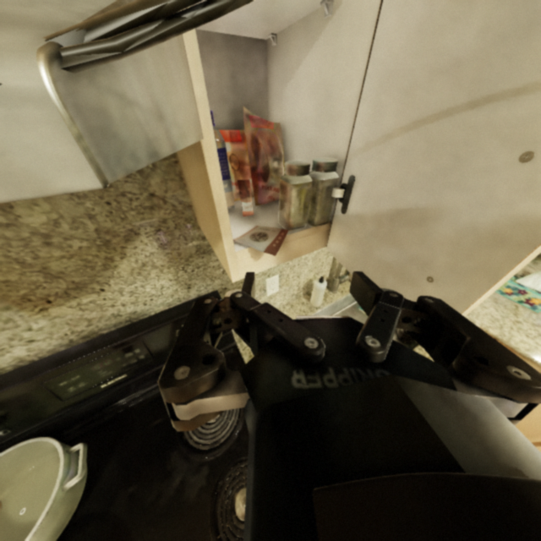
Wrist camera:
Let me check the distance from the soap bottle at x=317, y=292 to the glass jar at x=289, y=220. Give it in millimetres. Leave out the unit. 659
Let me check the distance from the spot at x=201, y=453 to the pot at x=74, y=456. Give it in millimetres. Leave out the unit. 331
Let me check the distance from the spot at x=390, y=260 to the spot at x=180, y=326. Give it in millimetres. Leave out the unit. 609
